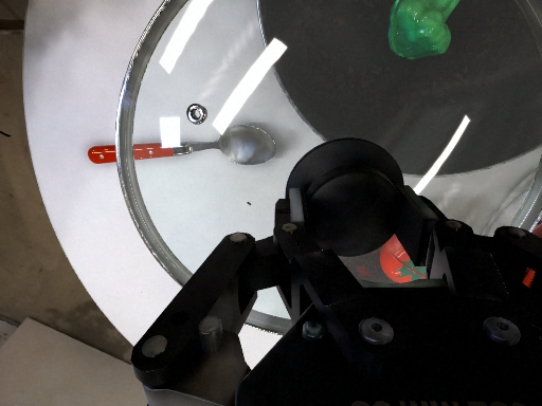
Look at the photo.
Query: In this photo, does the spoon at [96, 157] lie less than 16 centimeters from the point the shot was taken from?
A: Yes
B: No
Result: B
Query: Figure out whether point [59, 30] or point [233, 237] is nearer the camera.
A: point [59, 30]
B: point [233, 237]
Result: B
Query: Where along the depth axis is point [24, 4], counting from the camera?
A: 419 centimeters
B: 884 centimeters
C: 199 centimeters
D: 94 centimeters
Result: D
